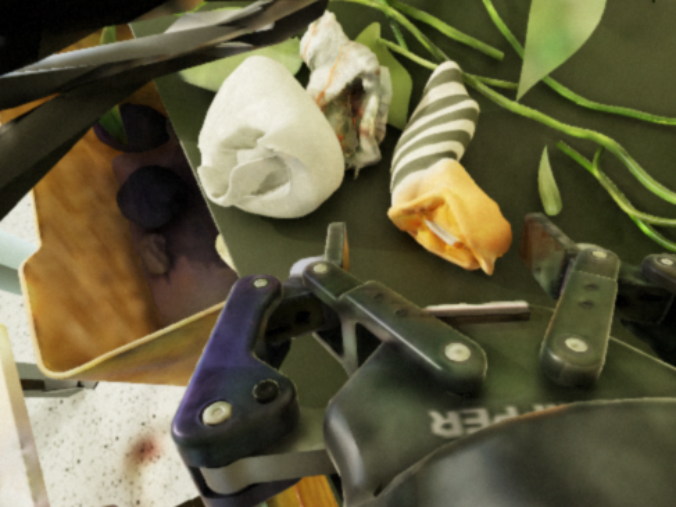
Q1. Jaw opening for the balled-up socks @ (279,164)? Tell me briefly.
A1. Something like 7.9 cm.

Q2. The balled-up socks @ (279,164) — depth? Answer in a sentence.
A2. I'd estimate 17.6 cm.

